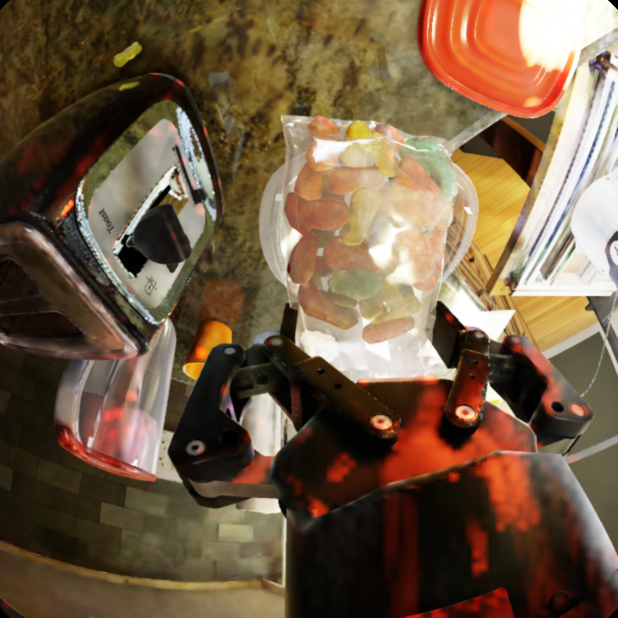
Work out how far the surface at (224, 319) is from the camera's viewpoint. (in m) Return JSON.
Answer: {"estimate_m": 0.464}
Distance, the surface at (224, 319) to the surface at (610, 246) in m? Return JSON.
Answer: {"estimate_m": 0.605}
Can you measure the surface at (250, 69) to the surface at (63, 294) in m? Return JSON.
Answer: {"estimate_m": 0.213}
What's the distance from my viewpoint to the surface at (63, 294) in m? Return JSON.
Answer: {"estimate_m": 0.125}
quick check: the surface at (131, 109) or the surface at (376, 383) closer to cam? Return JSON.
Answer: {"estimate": "surface at (376, 383)"}
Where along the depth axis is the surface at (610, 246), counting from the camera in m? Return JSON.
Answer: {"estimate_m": 0.255}
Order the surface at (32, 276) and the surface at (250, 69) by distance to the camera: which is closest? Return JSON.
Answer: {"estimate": "surface at (32, 276)"}
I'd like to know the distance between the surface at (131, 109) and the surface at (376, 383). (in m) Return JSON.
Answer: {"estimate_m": 0.206}
